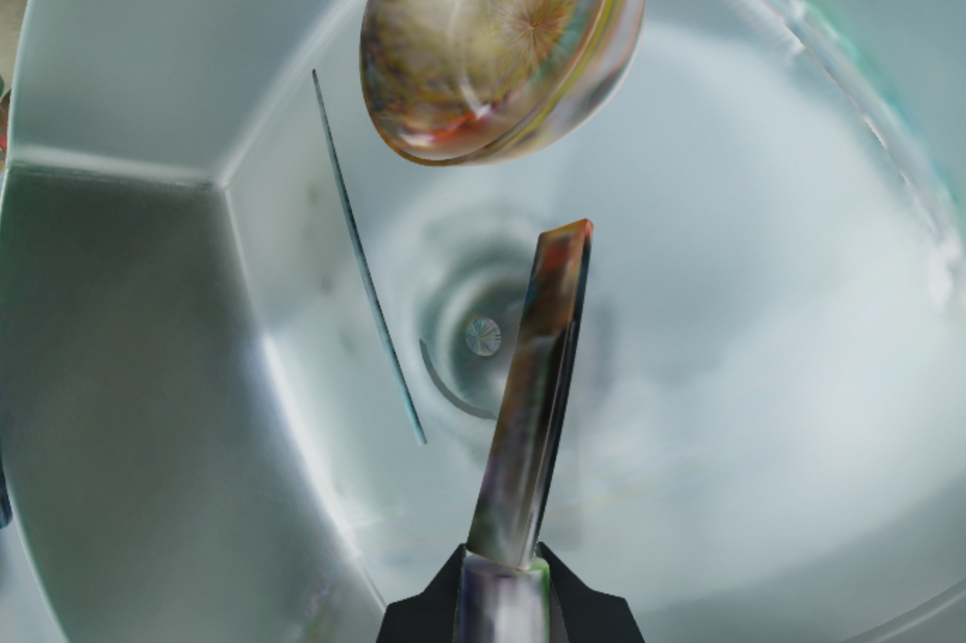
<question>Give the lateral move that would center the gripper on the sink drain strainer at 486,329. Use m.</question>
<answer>Best guess: 0.004 m to the left.</answer>
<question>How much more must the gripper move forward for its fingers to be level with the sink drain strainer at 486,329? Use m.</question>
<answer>About 0.092 m.</answer>
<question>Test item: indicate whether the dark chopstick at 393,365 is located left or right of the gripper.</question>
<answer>I'm going with left.</answer>
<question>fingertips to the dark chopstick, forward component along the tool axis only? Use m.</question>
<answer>The dark chopstick is 0.124 m ahead.</answer>
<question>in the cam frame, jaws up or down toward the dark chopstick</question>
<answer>Up, in its own frame.</answer>
